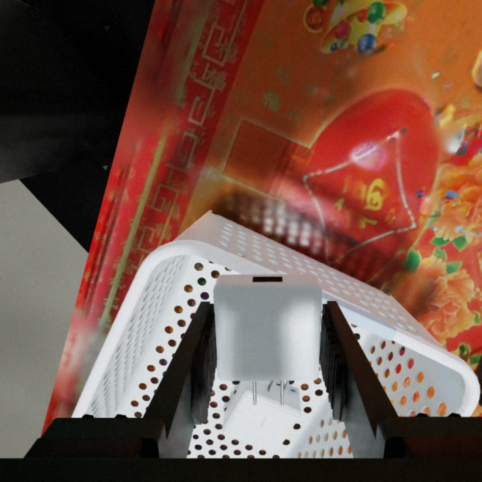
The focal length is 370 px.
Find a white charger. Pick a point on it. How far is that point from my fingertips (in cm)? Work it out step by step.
Where the fingertips would meet: at (268, 327), depth ≈ 16.6 cm
White charger: at (279, 342), depth ≈ 15.6 cm
Ahead = object depth - fingertip depth = 15.6 - 16.6 = -1.0 cm
Right of the fingertips ≈ 0.5 cm
Down from the fingertips ≈ 0.4 cm
Distance = √(ahead² + right² + down²) = √((-1.0)² + 0.5² + 0.4²) = 1.2 cm
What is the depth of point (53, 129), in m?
0.359
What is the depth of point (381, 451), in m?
0.087
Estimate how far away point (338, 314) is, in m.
0.152
